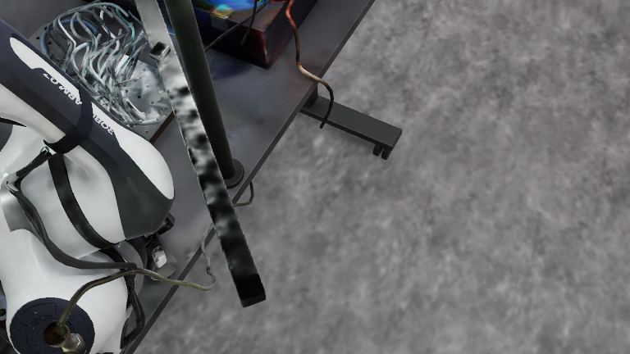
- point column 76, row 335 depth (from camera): 0.5 meters
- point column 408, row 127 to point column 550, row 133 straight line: 0.4 meters
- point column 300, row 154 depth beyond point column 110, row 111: 0.9 meters
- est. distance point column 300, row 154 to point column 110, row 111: 1.0 meters
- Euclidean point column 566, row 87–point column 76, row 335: 2.0 meters
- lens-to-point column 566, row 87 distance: 2.1 meters
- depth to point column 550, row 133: 2.0 meters
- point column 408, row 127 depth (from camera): 2.1 meters
